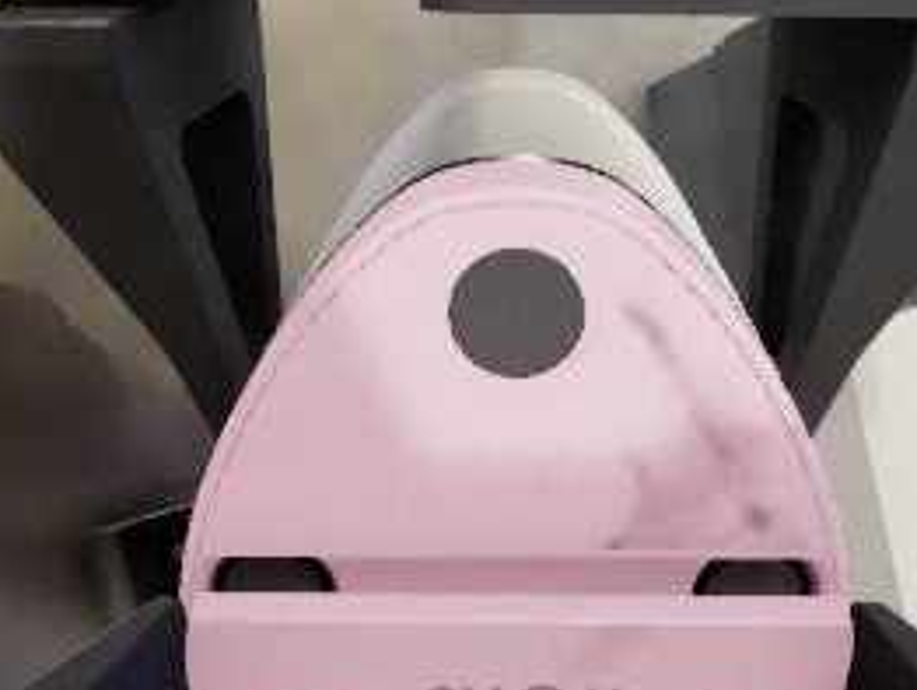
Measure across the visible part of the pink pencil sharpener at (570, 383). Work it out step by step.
Real size ≈ 5.4 cm
Endpoints: (245, 390), (780, 379)
Apparent size = √((780 − 245)² + (390 − 379)²) = 535 px
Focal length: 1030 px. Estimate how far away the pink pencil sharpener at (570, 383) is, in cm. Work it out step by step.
Distance = focal length × real size ÷ apparent size = 1030 × 5.4 ÷ 535 = 10.4 cm
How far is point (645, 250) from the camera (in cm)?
9.6
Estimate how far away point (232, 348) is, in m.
0.143
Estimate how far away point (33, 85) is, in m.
0.108
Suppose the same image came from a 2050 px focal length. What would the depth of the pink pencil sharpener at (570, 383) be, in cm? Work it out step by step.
Distance = focal length × real size ÷ apparent size = 2050 × 5.4 ÷ 535 = 20.7 cm
